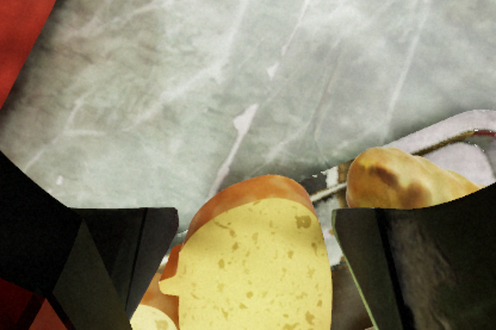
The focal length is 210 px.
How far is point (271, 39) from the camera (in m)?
0.132
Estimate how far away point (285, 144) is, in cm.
13.7
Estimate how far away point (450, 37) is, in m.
0.127
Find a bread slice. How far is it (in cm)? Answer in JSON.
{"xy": [241, 237], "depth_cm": 10.6}
